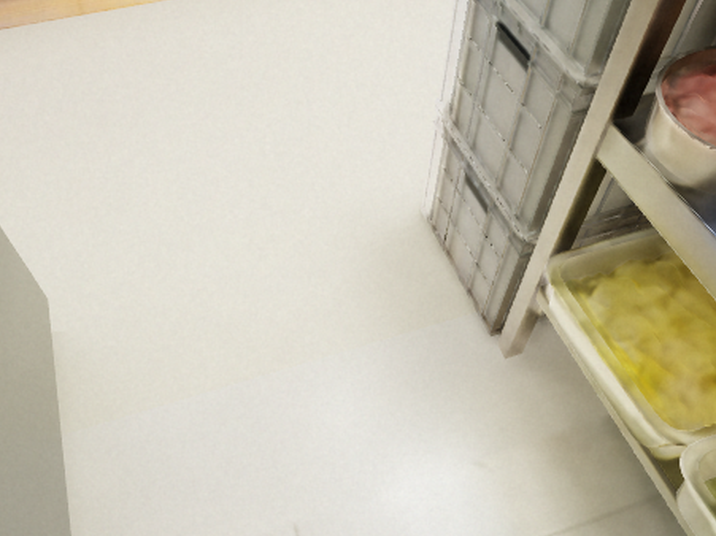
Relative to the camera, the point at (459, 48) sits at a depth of 109.6 cm.
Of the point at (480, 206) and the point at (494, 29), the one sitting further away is the point at (480, 206).
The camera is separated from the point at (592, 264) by 97.2 cm.
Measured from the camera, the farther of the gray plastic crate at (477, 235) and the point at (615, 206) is the gray plastic crate at (477, 235).
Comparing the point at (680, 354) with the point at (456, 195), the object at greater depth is the point at (456, 195).
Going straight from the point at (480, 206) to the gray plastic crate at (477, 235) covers 6.4 cm.
